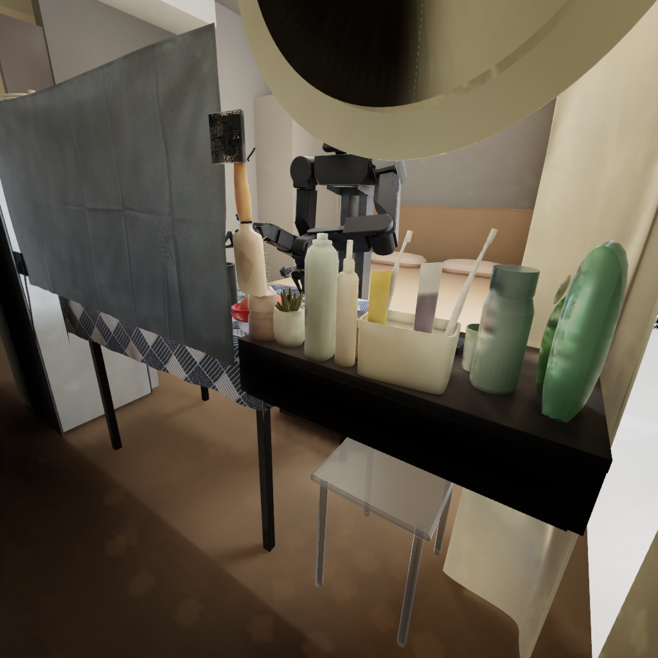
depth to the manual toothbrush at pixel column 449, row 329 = 58 cm.
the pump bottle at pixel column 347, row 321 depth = 62 cm.
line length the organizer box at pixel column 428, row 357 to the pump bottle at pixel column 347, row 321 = 15 cm.
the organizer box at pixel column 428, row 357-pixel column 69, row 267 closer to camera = The organizer box at pixel column 428, row 357.
